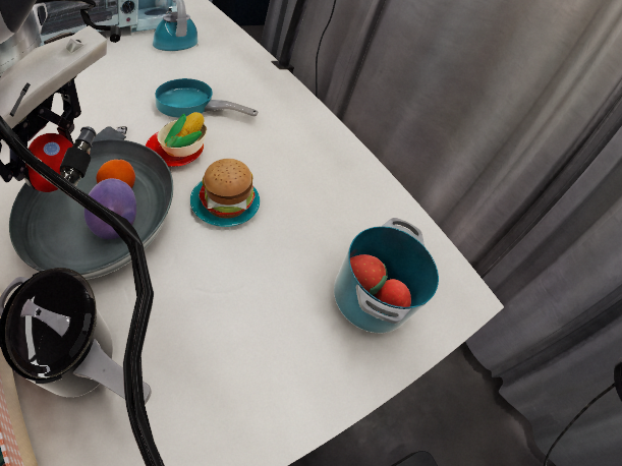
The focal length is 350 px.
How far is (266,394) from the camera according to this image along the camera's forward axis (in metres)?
0.351

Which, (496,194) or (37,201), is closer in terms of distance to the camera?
(37,201)

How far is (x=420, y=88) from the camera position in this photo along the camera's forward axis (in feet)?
3.665

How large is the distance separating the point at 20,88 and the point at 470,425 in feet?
4.887

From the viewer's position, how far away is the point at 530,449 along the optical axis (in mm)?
1055

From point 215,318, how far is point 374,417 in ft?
2.987

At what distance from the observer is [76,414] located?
0.284 meters

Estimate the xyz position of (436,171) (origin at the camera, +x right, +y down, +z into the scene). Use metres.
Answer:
(0.443, -0.224, 1.196)

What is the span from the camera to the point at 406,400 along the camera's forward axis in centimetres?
112.6

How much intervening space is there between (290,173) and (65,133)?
352 mm

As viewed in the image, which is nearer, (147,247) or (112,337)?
(112,337)

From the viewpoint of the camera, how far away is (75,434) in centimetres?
27.1

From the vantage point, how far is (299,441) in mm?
325

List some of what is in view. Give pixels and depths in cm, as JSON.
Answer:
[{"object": "teal kettle", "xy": [178, 36], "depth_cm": 76.0}, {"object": "teal pot", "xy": [419, 277], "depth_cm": 43.9}, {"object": "toy burger top bun", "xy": [228, 175], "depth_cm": 44.7}, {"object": "black pot", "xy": [97, 352], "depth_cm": 26.9}]

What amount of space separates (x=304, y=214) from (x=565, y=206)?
741 millimetres

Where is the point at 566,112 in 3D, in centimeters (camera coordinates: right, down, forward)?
(64.6, -32.5, 70.7)

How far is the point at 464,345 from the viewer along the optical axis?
1.317 meters

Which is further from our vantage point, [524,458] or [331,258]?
[524,458]
